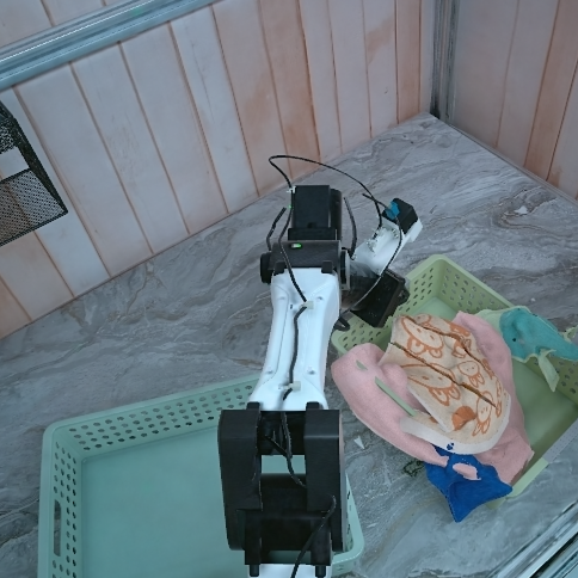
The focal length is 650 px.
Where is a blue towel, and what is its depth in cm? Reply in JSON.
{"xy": [456, 491], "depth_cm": 73.6}
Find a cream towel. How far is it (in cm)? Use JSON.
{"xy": [447, 393], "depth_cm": 74.1}
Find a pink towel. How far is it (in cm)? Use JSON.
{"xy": [352, 376], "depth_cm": 77.2}
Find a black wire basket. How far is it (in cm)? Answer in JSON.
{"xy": [18, 137], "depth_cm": 66.9}
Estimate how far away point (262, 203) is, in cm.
112.1
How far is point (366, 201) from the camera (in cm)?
110.9
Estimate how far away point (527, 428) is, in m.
0.83
